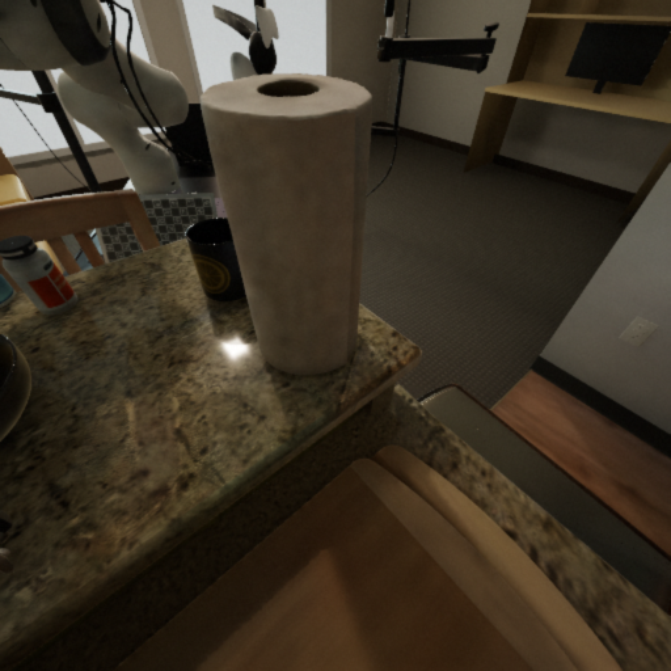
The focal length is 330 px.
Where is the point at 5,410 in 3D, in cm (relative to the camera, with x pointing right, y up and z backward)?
(-31.9, -7.3, -32.1)

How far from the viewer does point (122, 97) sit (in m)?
0.650

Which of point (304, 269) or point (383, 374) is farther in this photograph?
point (383, 374)

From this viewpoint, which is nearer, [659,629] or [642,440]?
[659,629]

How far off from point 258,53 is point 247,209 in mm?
929

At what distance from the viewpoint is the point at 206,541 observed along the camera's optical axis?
0.387 meters

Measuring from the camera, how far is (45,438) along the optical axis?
355 millimetres

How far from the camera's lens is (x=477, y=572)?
342 millimetres

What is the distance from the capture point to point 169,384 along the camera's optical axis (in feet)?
1.333

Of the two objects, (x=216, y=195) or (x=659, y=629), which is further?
(x=216, y=195)

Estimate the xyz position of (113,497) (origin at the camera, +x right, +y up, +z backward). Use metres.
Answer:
(-0.210, -0.153, -0.314)

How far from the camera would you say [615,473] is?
4.293ft

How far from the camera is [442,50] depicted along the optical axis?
0.646m

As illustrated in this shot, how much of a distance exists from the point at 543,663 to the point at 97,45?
85.5 cm

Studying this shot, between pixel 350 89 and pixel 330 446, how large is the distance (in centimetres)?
41.1

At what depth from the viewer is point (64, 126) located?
90.4 cm

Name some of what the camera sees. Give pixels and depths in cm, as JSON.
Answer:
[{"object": "white paper towel roll", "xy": [281, 122], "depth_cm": 22.2}, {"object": "wooden chair", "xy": [89, 207], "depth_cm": 62.8}]

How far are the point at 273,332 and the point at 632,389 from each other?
163.8 cm
